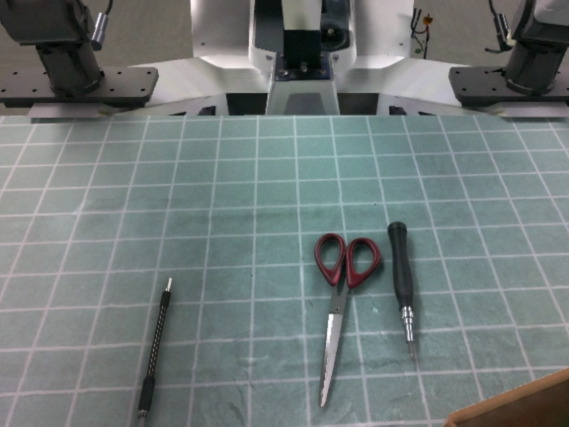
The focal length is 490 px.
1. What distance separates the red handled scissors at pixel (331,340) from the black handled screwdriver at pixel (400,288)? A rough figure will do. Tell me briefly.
About 8 centimetres apart.
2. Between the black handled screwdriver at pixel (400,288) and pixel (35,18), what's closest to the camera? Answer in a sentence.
The black handled screwdriver at pixel (400,288) is the nearer one.
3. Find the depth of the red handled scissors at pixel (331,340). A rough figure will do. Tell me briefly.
Estimated at 42 centimetres.
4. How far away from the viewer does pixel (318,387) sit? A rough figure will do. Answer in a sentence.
Its depth is about 40 centimetres.
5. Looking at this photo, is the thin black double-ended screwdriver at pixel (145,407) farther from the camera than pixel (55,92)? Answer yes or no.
no
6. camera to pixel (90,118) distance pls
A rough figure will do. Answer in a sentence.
It's 65 centimetres away.
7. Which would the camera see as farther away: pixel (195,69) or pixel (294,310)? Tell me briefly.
Pixel (195,69), I'd say.
